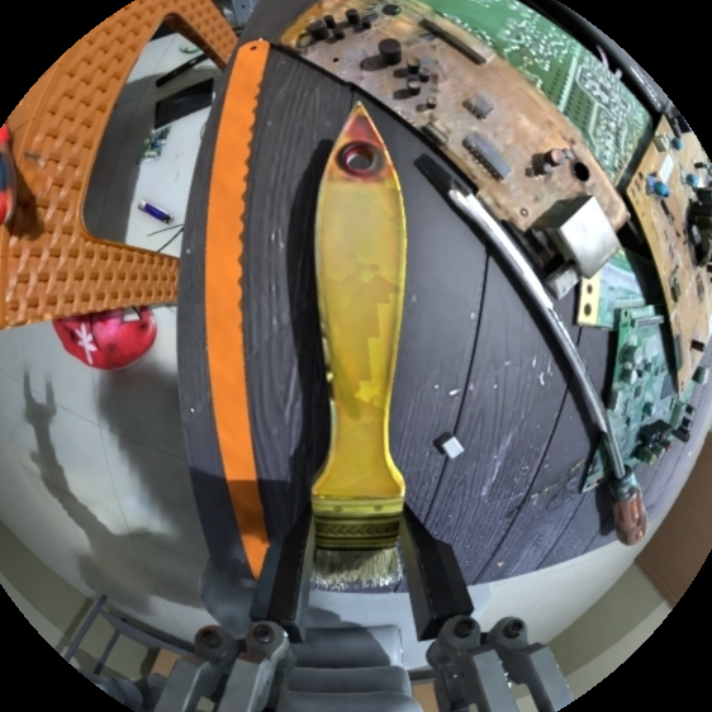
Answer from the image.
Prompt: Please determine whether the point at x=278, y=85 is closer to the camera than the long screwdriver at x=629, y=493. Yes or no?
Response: Yes.

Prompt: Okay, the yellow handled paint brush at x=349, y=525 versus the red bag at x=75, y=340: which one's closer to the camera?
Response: The yellow handled paint brush.

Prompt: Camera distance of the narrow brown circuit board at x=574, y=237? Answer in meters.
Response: Approximately 0.078 meters.

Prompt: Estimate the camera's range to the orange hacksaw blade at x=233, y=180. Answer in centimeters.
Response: Approximately 8.8 centimeters.

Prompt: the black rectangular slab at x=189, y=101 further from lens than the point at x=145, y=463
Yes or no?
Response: No.

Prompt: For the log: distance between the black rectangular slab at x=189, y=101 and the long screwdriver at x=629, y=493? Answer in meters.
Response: Approximately 0.850 meters.

